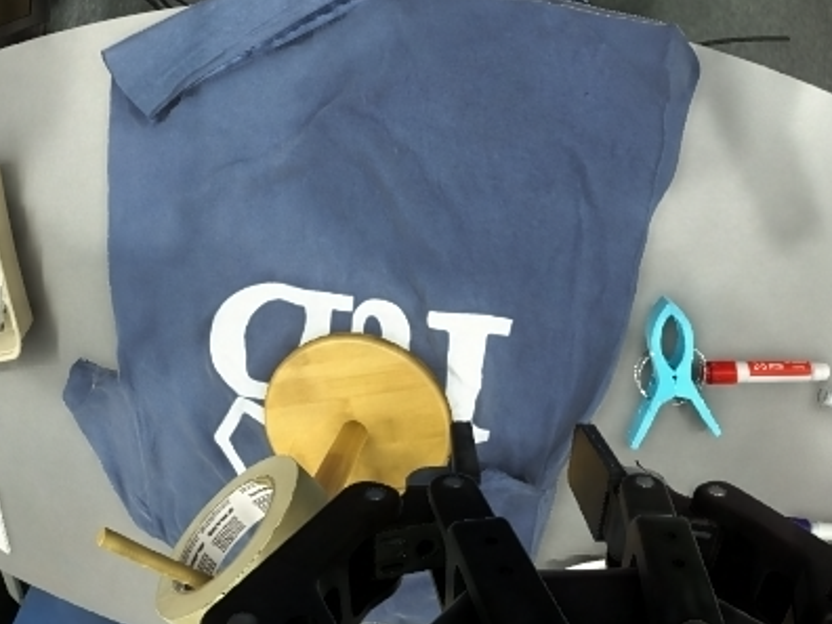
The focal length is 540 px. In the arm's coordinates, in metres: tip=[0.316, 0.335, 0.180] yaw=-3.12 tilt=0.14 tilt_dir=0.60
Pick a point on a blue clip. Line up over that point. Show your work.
Blue clip: pixel (669, 379)
Going straight down, the gripper lands at: (510, 285)
Error right in the image ≈ 0.127 m
Error up in the image ≈ -0.058 m
Image right, in the arm's axes = (cos(yaw), sin(yaw)) = (cos(-3.12), sin(-3.12)) = (-1.000, -0.022)
Image up, in the arm's axes = (-sin(yaw), cos(yaw)) = (0.022, -1.000)
Move = error right * image right + error up * image up = 0.127 * (-1.000, -0.022) + (-0.058) * (0.022, -1.000) = (-0.128, 0.055) m
New position = tip + move = (0.316, 0.335) + (-0.128, 0.055) = (0.188, 0.390) m
Distance to move = sqrt((-0.128)^2 + 0.055^2) = 0.139 m
Lined up before moving (within 0.02 m)? 0.139 >= 0.02, so no
